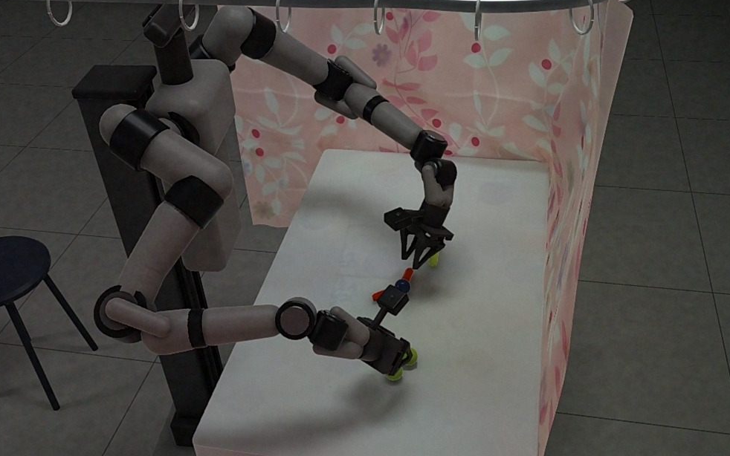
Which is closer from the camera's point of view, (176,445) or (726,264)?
(176,445)

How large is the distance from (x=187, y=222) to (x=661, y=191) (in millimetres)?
2357

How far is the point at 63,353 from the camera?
257.1cm

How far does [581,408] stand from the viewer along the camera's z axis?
227.7cm

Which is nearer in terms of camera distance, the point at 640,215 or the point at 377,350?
the point at 377,350

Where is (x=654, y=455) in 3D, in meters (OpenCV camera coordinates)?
(0.805, 0.633, 2.135)

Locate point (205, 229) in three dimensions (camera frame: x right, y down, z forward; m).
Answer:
(-0.318, 0.004, 1.530)

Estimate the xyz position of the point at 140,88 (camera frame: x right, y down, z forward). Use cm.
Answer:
(-41.1, -25.5, 140.3)

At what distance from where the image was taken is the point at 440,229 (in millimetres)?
1548

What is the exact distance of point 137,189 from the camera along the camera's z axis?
1.532 m

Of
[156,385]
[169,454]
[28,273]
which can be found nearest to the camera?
[169,454]

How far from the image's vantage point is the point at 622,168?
3250 millimetres

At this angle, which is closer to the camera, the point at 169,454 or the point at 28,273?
the point at 169,454

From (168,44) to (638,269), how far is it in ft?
6.490

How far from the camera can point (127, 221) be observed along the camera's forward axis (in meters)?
1.587

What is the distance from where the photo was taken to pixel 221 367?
6.468 ft

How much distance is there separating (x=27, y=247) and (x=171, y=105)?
46.62 inches

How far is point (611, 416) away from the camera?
7.375 feet

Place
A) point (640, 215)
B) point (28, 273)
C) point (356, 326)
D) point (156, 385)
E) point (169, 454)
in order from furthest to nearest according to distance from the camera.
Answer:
point (640, 215), point (156, 385), point (28, 273), point (169, 454), point (356, 326)

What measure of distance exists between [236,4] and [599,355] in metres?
1.972

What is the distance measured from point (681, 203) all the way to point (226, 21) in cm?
219.4

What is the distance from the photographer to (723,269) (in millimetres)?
2717

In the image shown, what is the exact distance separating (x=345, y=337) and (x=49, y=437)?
1432mm
